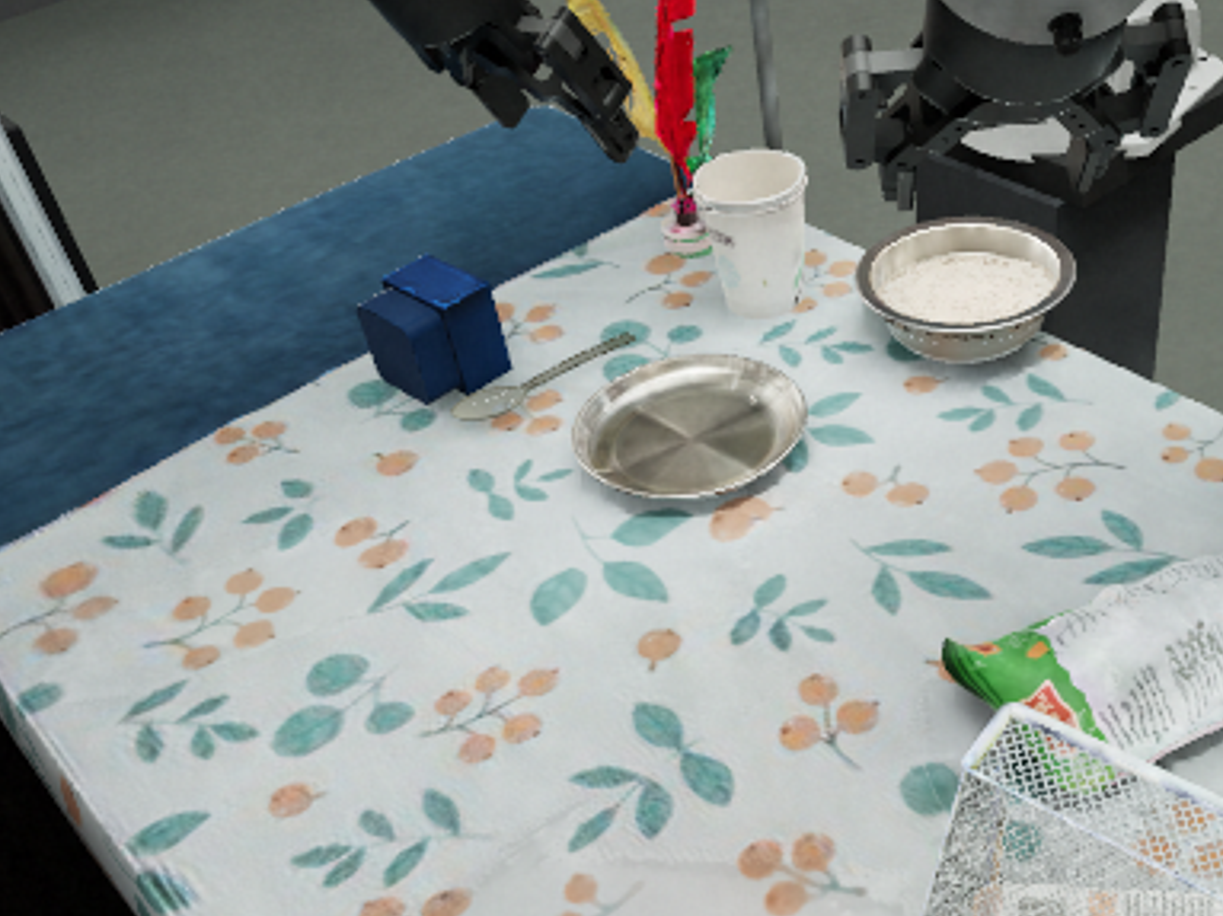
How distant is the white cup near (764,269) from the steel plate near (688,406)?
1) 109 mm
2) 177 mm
1)
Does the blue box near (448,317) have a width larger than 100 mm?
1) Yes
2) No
2)
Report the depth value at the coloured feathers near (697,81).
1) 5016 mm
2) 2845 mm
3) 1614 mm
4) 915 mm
4)
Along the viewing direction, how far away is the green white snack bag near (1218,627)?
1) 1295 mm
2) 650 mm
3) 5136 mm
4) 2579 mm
2)
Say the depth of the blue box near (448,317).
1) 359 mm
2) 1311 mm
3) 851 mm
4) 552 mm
3)
